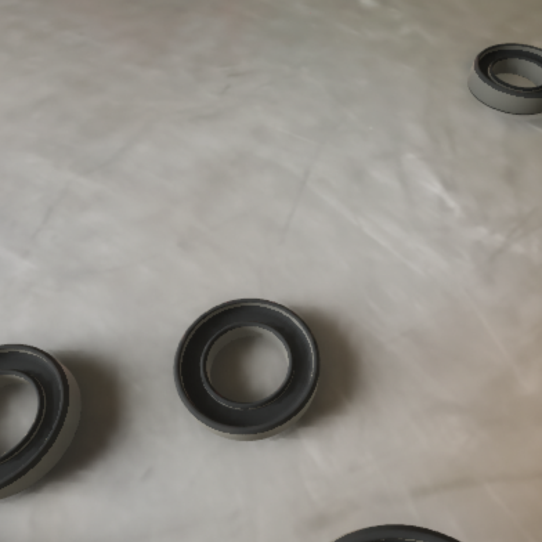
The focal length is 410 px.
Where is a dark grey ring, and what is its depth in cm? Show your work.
Pixel: (192, 368)
Edge pixels: (173, 369), (319, 369)
Span in pixels = 319 - 173 = 146 px
Actual span ~ 7.2 cm
Depth = focal length * actual span / span in pixels = 410 * 7.2 / 146 = 20.2 cm
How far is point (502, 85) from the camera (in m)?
0.33
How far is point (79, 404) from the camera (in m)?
0.21
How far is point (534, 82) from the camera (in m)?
0.35
